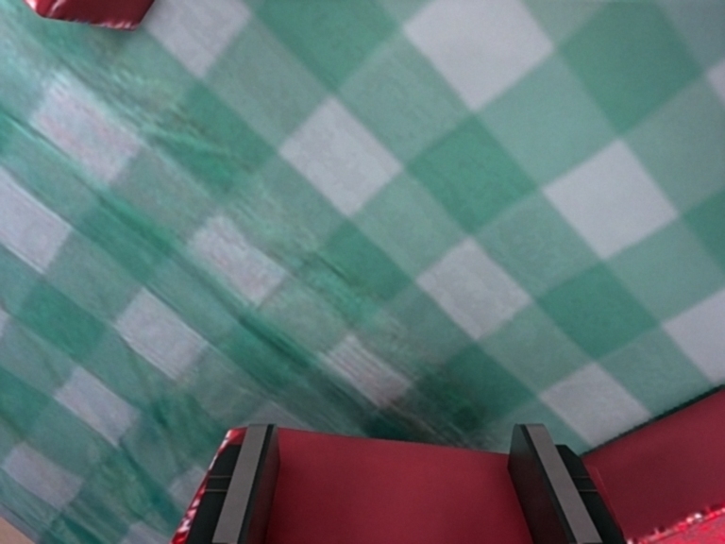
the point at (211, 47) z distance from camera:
16.8 cm.
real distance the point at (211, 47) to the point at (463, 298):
12.8 cm.
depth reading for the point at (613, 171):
17.0 cm.
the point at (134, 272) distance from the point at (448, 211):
13.1 cm.
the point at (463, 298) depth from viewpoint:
19.7 cm.
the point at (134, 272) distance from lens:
20.8 cm.
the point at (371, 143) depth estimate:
17.6 cm.
